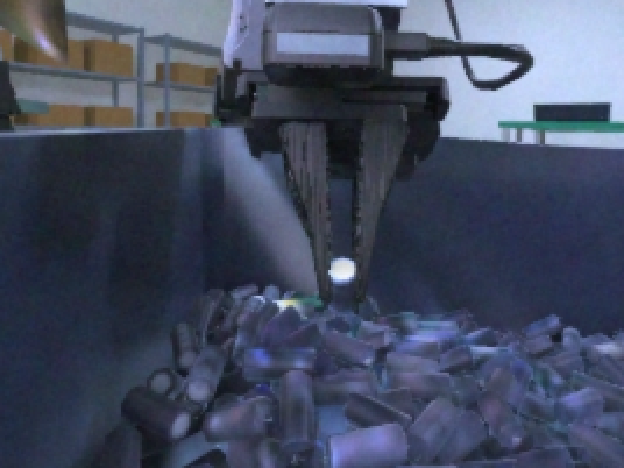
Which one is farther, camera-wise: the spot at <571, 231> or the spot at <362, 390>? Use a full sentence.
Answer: Ranking the spot at <571, 231> and the spot at <362, 390> by depth, the farther comes out as the spot at <571, 231>.
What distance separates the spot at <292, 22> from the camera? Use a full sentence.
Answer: The distance between the lens and the spot at <292, 22> is 0.143 m.
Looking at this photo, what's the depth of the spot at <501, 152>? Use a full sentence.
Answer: The spot at <501, 152> has a depth from the camera of 0.346 m.
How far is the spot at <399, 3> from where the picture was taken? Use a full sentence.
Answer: Relative to the camera, the spot at <399, 3> sits at a depth of 0.152 m.
